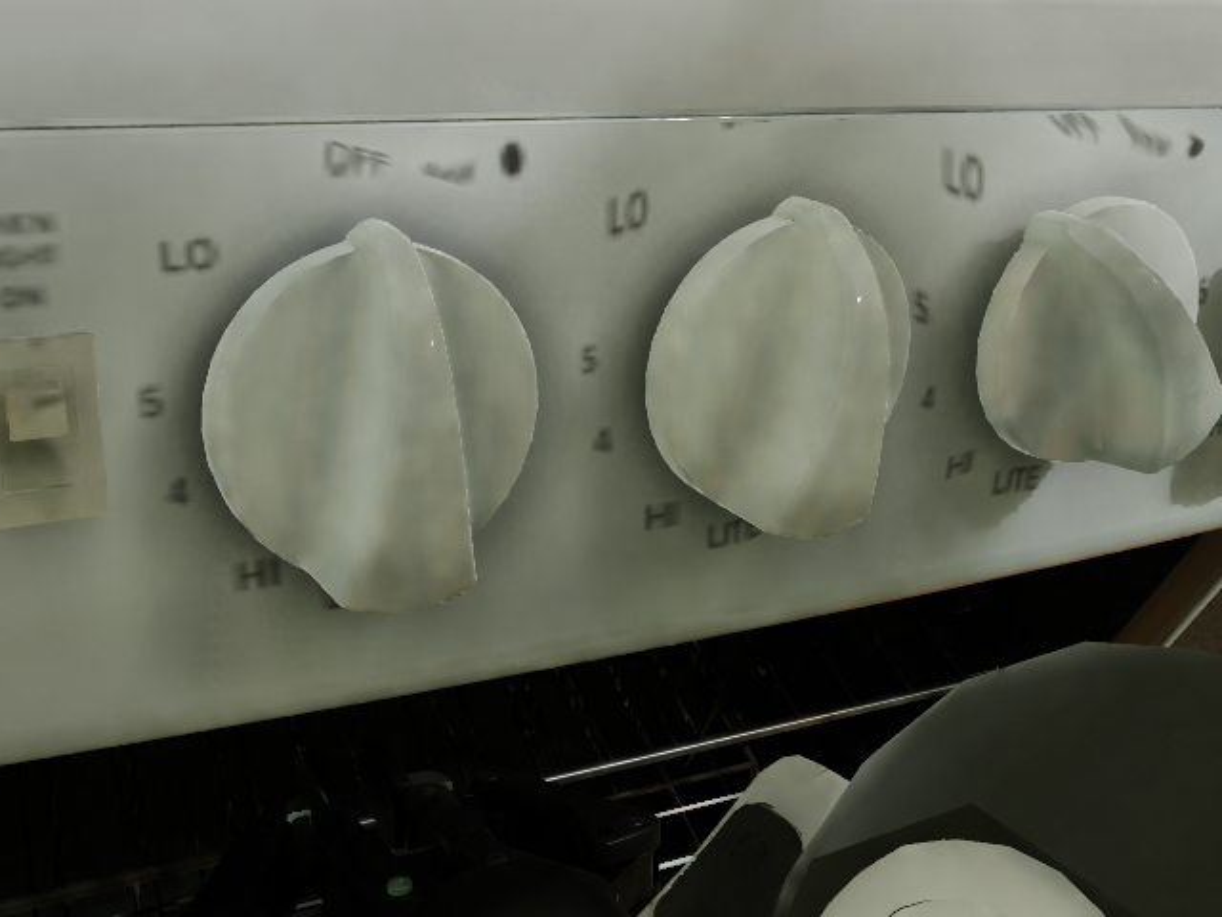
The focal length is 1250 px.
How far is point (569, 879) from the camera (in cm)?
27.6
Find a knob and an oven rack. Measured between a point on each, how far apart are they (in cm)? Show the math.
Knob: at (380, 367), depth ≈ 16.5 cm
Oven rack: at (676, 751), depth ≈ 46.1 cm
Offset in the image plane ≈ 14.6 cm
Depth offset = 46.1 - 16.5 = 29.6 cm
Distance = sqrt(offset in the image plane^2 + depth offset^2) = sqrt(14.6^2 + 29.6^2) = 33.0 cm
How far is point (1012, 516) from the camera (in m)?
0.258
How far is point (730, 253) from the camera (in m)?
0.197
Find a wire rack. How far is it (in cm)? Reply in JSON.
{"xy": [688, 807], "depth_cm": 51.0}
